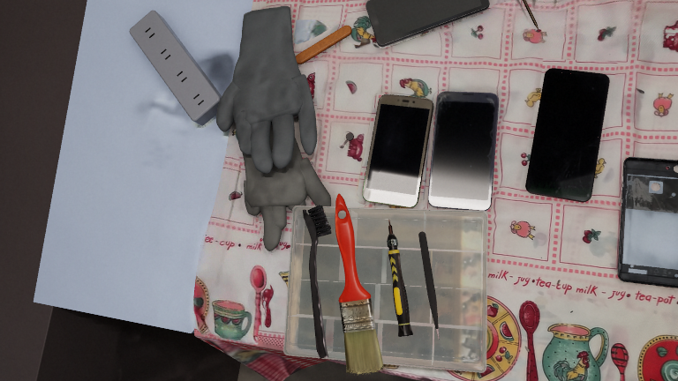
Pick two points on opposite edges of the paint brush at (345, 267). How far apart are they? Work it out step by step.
True span ≈ 19.4 cm
Endpoints: (335, 210), (365, 373)
Span in pixels = √((365 - 335)² + (373 - 210)²) = 166 px
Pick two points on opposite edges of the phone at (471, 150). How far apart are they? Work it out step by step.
True span ≈ 7.9 cm
Endpoints: (432, 148), (495, 152)
Span in pixels = √((495 - 432)² + (152 - 148)²) = 63 px
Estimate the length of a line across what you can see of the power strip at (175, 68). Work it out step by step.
True span ≈ 5.4 cm
Endpoints: (162, 79), (192, 57)
Span in pixels = √((192 - 162)² + (79 - 57)²) = 37 px
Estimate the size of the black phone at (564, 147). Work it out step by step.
True span ≈ 16.5 cm
Endpoints: (557, 198), (577, 70)
Span in pixels = √((577 - 557)² + (198 - 70)²) = 130 px
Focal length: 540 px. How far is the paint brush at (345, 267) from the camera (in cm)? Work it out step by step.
Depth = focal length · true span / span in pixels = 540 · 19.4 / 166 = 63.1 cm
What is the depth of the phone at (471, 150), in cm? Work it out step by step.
Depth = focal length · true span / span in pixels = 540 · 7.9 / 63 = 67.7 cm
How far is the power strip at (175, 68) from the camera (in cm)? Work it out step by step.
Depth = focal length · true span / span in pixels = 540 · 5.4 / 37 = 78.8 cm
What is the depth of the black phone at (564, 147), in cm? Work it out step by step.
Depth = focal length · true span / span in pixels = 540 · 16.5 / 130 = 68.5 cm
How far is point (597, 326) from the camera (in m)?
0.636
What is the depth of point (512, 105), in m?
0.697
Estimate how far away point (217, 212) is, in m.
0.764
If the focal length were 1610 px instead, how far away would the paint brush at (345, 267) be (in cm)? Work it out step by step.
Depth = focal length · true span / span in pixels = 1610 · 19.4 / 166 = 188.2 cm
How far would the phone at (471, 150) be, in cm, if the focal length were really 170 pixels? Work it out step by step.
Depth = focal length · true span / span in pixels = 170 · 7.9 / 63 = 21.3 cm
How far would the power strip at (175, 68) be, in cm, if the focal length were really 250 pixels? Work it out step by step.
Depth = focal length · true span / span in pixels = 250 · 5.4 / 37 = 36.5 cm
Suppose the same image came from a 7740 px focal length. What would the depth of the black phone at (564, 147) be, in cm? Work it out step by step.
Depth = focal length · true span / span in pixels = 7740 · 16.5 / 130 = 982.4 cm
